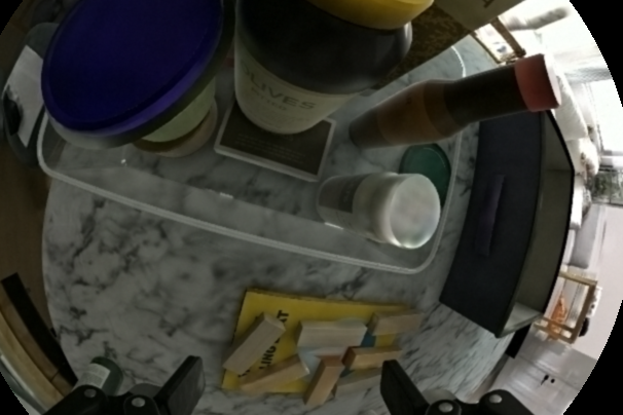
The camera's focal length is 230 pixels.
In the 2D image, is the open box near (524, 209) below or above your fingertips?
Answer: above
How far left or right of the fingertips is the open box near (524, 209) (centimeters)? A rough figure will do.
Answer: 27 cm to the right
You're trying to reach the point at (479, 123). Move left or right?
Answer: right
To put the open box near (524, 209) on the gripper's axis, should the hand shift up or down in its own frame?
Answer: up
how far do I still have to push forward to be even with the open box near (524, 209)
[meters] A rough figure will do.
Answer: approx. 0.07 m
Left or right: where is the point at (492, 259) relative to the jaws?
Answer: right
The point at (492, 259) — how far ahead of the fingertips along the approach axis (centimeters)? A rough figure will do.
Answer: approx. 11 cm
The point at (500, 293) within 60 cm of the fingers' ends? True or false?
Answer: true
